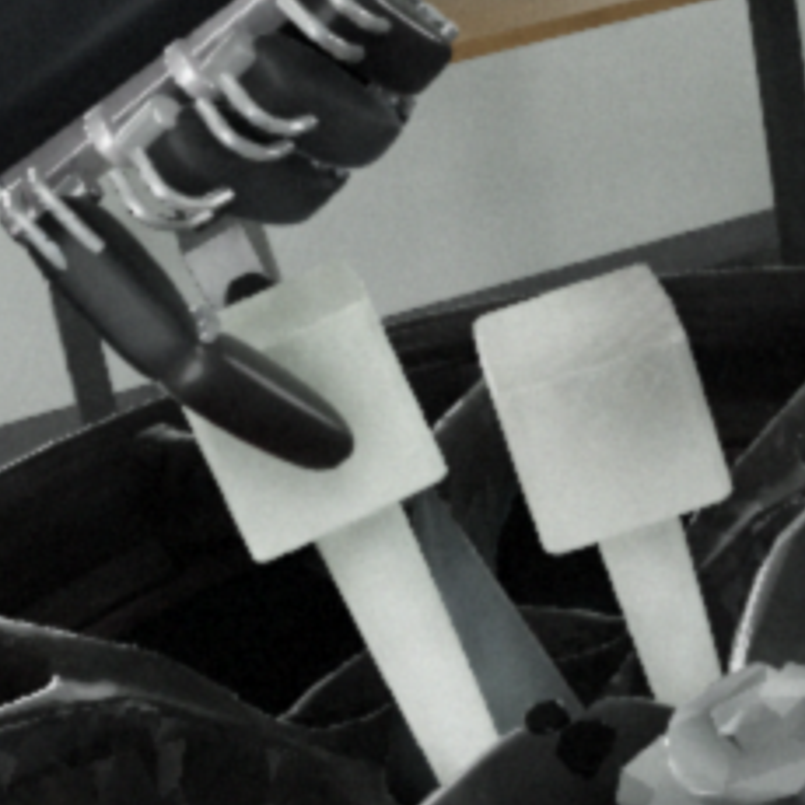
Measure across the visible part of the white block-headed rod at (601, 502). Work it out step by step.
True size: about 4.1 cm
Opposite edges: (535, 525), (723, 462)
Apparent size = sqrt((723 - 535)^2 + (525 - 462)^2) = 198 px
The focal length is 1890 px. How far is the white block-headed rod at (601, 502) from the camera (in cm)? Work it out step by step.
Distance = focal length * true size / apparent size = 1890 * 4.1 / 198 = 39.1 cm
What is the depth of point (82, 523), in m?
0.616
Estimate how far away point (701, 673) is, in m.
0.430
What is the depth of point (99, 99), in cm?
33.5
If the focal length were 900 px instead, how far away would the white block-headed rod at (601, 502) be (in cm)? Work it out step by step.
Distance = focal length * true size / apparent size = 900 * 4.1 / 198 = 18.6 cm
